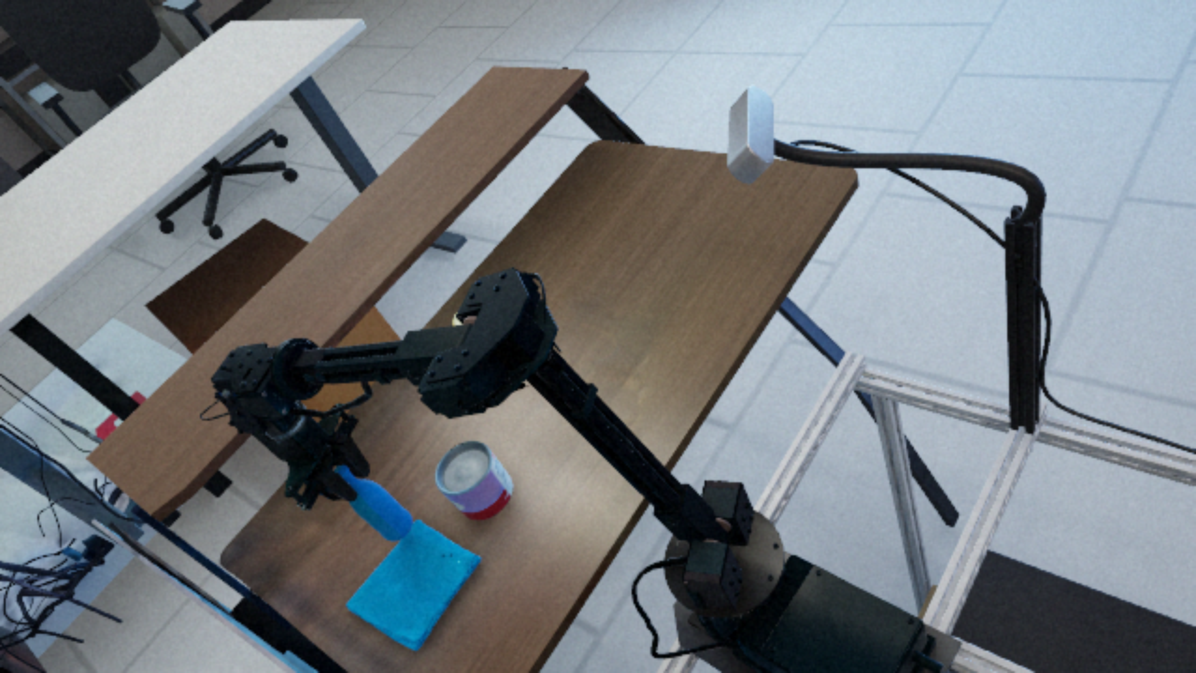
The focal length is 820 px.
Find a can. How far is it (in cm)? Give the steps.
Pixel: (479, 488)
Opposite edges: (447, 452), (503, 508)
Span in pixels = sqrt((503 - 447)**2 + (508 - 452)**2) = 79 px
Physical span ~ 8.4 cm
Depth = focal length * physical span / span in pixels = 820 * 8.4 / 79 = 87.2 cm
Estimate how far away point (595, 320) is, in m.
1.017
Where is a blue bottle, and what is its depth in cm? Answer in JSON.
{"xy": [382, 516], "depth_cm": 81.3}
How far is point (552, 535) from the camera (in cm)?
82.6
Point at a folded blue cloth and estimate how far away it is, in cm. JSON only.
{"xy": [410, 612], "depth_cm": 81.2}
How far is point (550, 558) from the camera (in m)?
0.809
